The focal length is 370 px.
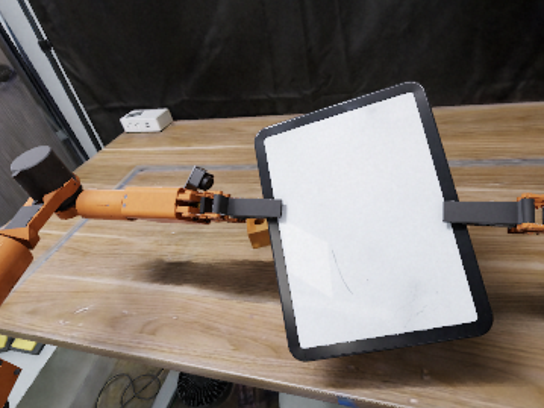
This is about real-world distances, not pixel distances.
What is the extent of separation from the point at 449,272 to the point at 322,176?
17.2 centimetres

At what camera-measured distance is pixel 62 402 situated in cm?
146.1

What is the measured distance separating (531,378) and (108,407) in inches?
59.63

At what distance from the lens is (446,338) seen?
1.178 feet

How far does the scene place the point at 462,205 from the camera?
0.363m

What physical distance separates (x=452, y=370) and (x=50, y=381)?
54.42 inches

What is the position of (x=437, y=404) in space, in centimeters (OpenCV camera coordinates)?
(17.9, 21.5, 39.4)

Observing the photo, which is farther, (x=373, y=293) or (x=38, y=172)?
(x=38, y=172)

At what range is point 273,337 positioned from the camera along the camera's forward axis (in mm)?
511

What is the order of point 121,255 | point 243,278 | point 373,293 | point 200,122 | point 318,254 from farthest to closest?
1. point 200,122
2. point 121,255
3. point 243,278
4. point 318,254
5. point 373,293

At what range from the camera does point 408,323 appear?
376mm

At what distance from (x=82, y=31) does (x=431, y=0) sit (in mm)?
937

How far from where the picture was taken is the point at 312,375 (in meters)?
0.456

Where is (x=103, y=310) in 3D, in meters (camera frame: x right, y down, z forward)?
(-0.267, 0.170, 0.633)

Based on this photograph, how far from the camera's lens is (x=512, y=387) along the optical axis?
15.19 inches

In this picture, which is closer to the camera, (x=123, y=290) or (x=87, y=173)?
(x=123, y=290)

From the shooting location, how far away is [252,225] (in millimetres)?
650

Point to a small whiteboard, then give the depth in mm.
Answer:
(390,279), 389 mm
